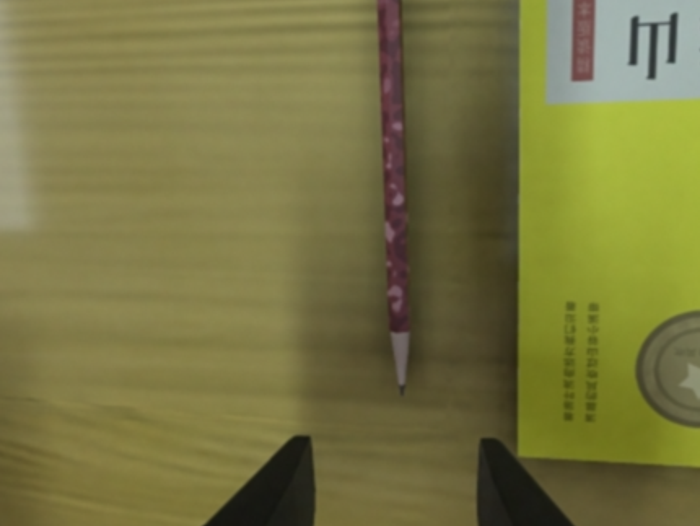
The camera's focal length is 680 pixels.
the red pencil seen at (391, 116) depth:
19cm
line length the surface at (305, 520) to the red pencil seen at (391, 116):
12cm
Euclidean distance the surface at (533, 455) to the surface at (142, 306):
14cm
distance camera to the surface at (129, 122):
22cm
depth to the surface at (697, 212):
18cm
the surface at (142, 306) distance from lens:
24cm
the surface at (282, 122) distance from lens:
21cm
